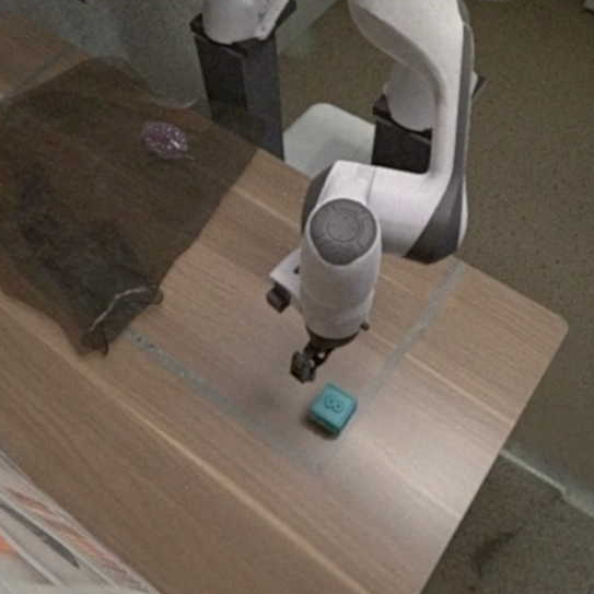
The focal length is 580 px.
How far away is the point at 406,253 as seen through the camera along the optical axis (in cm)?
65.6

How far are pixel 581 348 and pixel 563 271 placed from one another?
29.0 centimetres

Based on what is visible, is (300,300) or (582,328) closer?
(300,300)

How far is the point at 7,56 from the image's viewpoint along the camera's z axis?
4.469 feet

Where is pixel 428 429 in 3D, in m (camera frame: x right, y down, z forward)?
(0.212, 0.213, 0.930)

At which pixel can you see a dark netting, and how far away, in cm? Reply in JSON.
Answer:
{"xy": [112, 237], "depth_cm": 110.6}

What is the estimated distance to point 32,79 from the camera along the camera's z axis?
1.325 meters

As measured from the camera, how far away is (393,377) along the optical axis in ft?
3.187

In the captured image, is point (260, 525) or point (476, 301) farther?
point (476, 301)

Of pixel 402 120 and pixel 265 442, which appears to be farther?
pixel 402 120

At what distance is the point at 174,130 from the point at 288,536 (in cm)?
79.3

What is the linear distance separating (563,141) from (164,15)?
158.1 cm

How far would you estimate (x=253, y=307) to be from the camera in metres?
1.040

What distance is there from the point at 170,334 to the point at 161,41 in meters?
1.309

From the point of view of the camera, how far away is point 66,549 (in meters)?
0.532

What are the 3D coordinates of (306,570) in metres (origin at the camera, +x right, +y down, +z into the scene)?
(0.015, 0.396, 0.843)

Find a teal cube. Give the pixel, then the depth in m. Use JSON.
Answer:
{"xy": [332, 405], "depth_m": 0.895}

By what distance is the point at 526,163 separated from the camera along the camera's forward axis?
224.7 centimetres

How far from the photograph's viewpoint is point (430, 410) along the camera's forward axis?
944 millimetres
